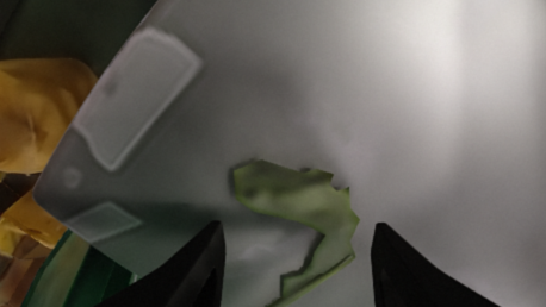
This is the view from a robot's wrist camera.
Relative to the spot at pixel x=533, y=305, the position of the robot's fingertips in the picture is higher.
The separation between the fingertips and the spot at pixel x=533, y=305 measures 7 inches.
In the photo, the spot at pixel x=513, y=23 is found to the right of the gripper.
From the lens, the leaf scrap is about 4 inches away.
